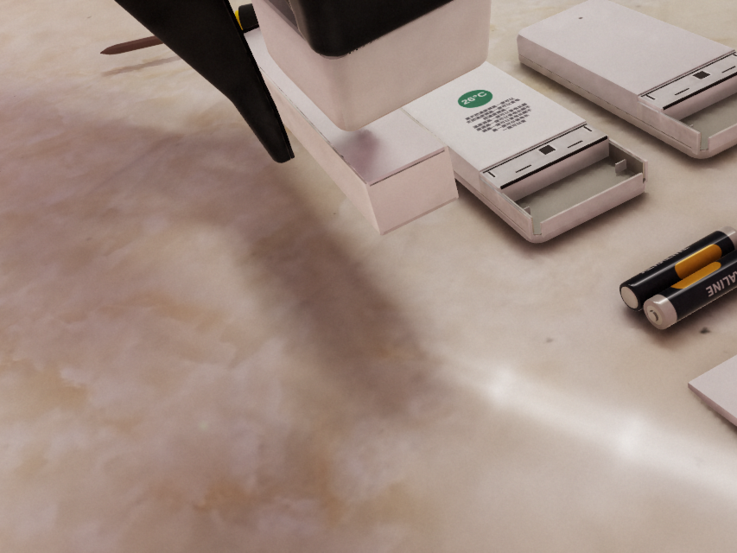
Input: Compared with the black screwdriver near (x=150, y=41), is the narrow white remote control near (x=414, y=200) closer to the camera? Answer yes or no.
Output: Yes.
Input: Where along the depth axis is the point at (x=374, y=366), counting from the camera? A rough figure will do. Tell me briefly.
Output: Approximately 26cm.
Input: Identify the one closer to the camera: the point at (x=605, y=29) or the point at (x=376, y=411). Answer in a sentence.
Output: The point at (x=376, y=411) is nearer.
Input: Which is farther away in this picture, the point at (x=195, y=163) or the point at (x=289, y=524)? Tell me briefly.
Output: Looks like the point at (x=195, y=163).
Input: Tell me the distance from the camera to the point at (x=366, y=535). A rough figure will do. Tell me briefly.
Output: 21cm, roughly.
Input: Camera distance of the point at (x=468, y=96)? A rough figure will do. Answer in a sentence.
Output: It's roughly 34cm from the lens.
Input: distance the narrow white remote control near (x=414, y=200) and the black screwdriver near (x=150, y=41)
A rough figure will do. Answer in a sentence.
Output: That's roughly 34cm.
